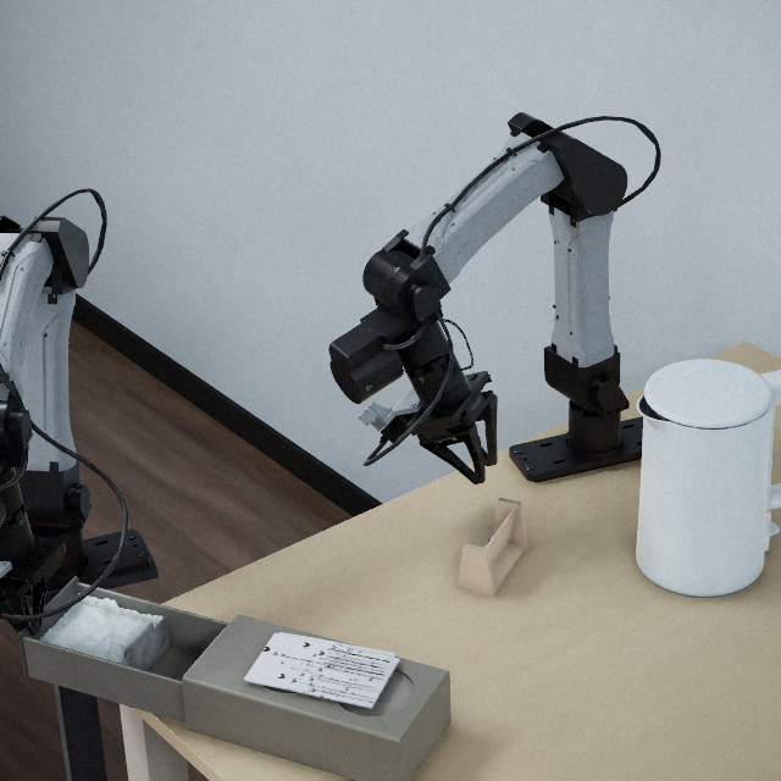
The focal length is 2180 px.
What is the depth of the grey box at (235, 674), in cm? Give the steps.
True size ≈ 13.5 cm
Edge pixels: (218, 739), (251, 617)
Apparent size = sqrt((251 - 218)^2 + (739 - 617)^2) = 126 px
Depth = focal length * true size / apparent size = 2180 * 13.5 / 126 = 233.6 cm
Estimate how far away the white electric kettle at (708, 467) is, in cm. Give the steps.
True size ≈ 26.2 cm
Edge pixels: (708, 358), (708, 597)
Apparent size = 597 - 358 = 239 px
Depth = focal length * true size / apparent size = 2180 * 26.2 / 239 = 239.0 cm
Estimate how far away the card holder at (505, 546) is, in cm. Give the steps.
True size ≈ 11.8 cm
Edge pixels: (465, 590), (522, 508)
Apparent size = sqrt((522 - 465)^2 + (590 - 508)^2) = 100 px
Depth = focal length * true size / apparent size = 2180 * 11.8 / 100 = 257.2 cm
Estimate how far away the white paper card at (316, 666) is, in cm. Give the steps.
True size ≈ 13.8 cm
Edge pixels: (259, 654), (387, 681)
Apparent size = sqrt((387 - 259)^2 + (681 - 654)^2) = 131 px
Depth = focal length * true size / apparent size = 2180 * 13.8 / 131 = 229.6 cm
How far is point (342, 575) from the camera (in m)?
2.455
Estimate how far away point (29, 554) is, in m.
2.236
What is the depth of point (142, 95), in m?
3.970
